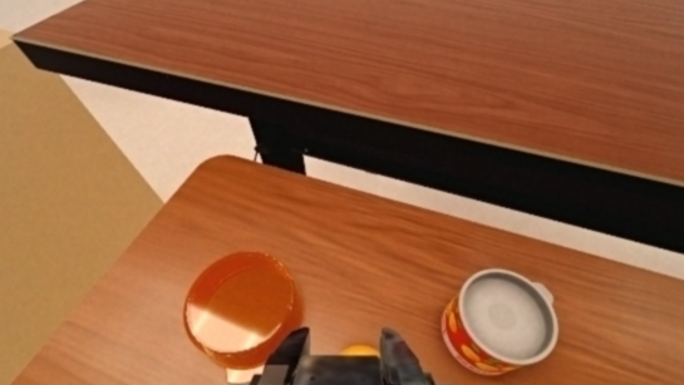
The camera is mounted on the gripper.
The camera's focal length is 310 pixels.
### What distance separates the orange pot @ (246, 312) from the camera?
224 millimeters

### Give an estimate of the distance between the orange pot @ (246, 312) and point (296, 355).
96 millimeters

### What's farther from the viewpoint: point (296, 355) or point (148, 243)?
Point (148, 243)

